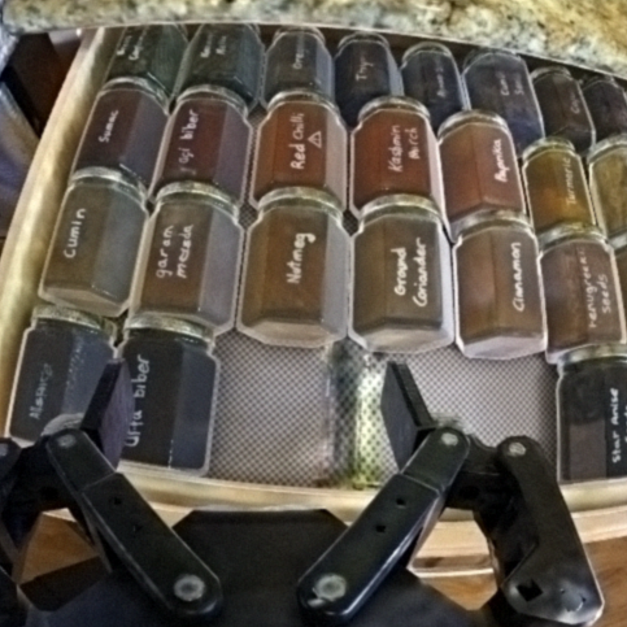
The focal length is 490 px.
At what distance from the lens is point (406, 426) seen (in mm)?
142

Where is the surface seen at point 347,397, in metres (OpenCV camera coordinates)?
(0.026, 0.063, 0.366)

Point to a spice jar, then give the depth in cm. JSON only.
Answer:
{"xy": [301, 310], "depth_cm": 31.2}

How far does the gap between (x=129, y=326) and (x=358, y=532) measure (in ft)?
0.84

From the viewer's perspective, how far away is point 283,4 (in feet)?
1.02

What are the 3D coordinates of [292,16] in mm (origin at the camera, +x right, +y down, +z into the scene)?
(-11, -222, 321)

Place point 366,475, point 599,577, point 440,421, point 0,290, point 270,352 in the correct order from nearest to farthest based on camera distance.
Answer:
point 440,421 < point 0,290 < point 366,475 < point 270,352 < point 599,577

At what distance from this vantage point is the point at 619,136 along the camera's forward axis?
15.38 inches

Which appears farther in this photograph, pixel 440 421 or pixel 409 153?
pixel 409 153

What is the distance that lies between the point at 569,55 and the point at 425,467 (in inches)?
14.92

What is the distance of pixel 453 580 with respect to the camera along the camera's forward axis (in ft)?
3.33

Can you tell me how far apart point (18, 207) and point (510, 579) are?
1.208 feet

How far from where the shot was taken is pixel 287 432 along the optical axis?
0.35m

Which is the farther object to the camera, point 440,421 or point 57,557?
point 57,557

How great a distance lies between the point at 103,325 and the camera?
0.32 metres

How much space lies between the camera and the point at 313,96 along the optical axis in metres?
0.37

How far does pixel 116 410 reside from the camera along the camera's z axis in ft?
0.46

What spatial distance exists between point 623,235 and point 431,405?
0.23 meters
